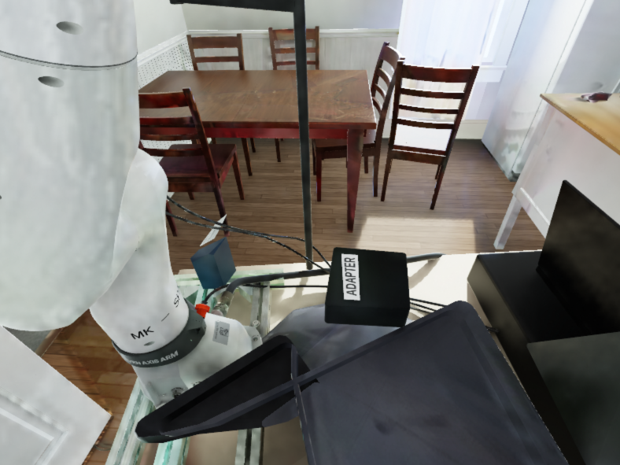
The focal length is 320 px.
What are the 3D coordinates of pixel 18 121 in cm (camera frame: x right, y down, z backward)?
(-20.5, -7.7, -23.2)

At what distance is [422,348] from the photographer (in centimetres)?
47.1

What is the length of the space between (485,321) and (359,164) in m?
1.290

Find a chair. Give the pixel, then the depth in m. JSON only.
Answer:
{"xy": [180, 164], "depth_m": 2.051}

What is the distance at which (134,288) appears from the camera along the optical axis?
0.413 m

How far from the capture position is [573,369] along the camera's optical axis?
1.341 feet

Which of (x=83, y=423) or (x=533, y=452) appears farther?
(x=83, y=423)

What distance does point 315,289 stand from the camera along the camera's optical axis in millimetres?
778

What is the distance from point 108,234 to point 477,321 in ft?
1.689

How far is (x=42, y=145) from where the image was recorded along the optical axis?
244mm

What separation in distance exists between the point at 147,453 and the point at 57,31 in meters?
0.598

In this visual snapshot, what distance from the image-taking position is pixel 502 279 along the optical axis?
0.665 meters

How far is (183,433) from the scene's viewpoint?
0.389 metres

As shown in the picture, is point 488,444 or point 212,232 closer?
point 488,444

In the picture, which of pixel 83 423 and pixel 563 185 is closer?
pixel 563 185

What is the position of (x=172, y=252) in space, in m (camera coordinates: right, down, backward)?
(-0.888, 0.144, -2.070)

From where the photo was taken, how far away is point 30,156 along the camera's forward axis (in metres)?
0.247

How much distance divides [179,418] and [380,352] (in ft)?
0.956

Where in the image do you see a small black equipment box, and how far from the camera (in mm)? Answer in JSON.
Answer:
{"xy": [366, 281], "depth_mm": 505}
